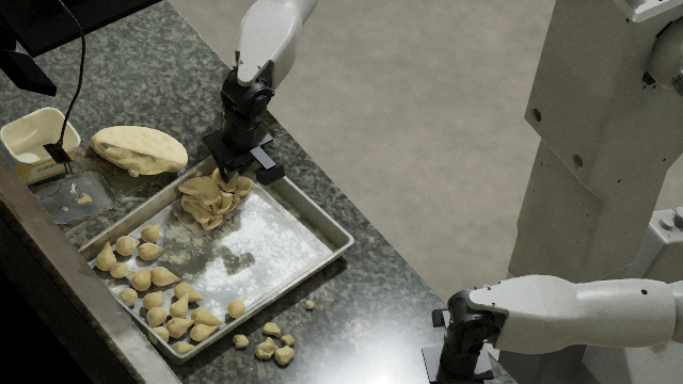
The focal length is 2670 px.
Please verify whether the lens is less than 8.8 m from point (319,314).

Yes.

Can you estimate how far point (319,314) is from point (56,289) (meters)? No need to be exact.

0.4 m.

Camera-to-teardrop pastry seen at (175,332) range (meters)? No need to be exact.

4.4 m.

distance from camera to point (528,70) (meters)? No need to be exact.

6.3 m.

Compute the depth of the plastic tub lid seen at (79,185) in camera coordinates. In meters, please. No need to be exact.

4.6 m.

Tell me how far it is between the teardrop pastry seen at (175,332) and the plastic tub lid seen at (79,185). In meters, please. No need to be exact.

0.4 m.

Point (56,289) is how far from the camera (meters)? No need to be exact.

4.3 m.

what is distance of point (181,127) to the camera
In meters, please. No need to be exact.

4.7 m.

